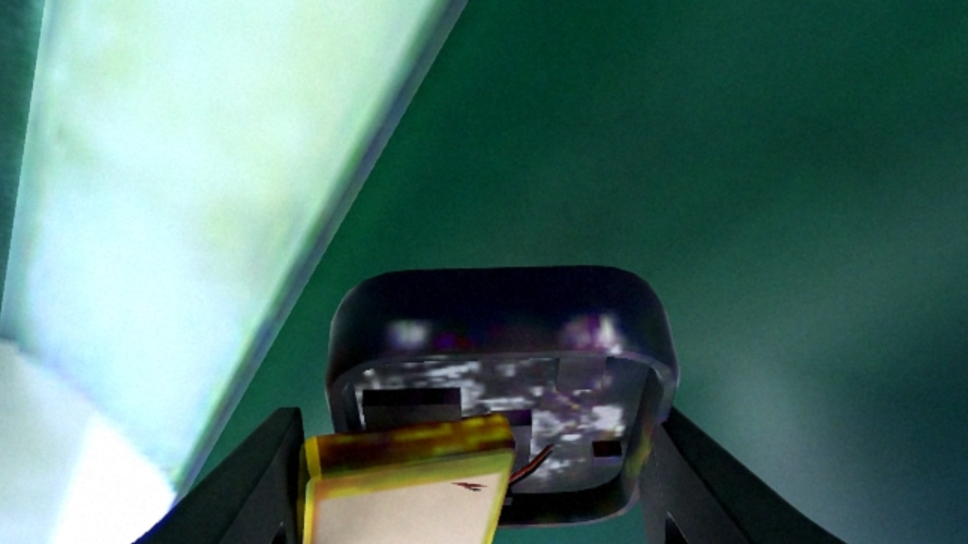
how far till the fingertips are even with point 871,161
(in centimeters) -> Point 871,161: 2.9 centimeters.
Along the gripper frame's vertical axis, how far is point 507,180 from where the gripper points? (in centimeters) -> In the tool frame, the vertical correction needed to align with point 507,180 is 2.4 centimeters up.
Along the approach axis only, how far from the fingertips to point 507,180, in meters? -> 0.031 meters in the pointing direction.
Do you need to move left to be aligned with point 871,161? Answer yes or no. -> No
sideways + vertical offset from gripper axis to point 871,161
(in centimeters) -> It's 6.2 centimeters to the right and 2.7 centimeters up.
